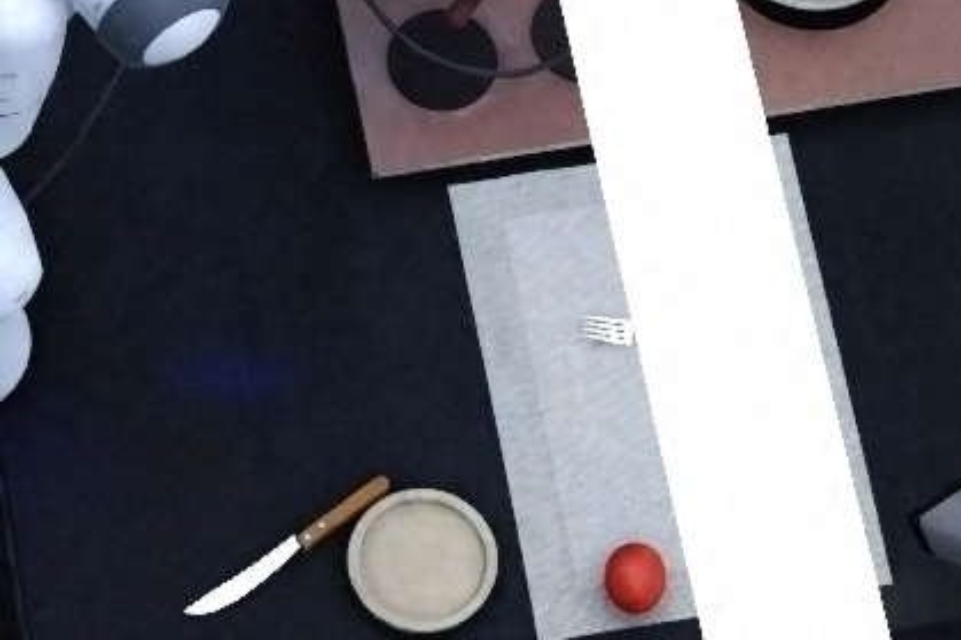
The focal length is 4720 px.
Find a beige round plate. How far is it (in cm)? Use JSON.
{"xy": [420, 563], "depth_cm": 404.9}
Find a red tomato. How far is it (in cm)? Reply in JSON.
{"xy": [624, 583], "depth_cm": 402.1}
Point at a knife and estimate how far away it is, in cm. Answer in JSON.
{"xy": [241, 583], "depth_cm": 402.6}
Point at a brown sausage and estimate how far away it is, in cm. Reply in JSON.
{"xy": [459, 5], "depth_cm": 411.4}
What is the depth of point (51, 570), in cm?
401.7
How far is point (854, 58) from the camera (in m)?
4.270
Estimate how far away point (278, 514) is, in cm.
406.2
